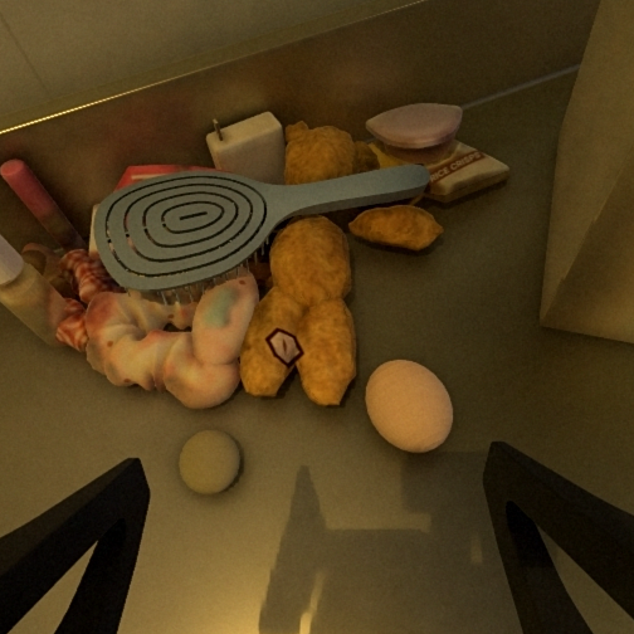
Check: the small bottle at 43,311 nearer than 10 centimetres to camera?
No.
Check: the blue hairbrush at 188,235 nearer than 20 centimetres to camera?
No.
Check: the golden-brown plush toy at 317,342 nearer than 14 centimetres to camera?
No.
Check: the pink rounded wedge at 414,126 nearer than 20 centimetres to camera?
No.
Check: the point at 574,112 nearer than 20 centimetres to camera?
No.
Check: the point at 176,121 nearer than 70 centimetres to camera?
Yes.
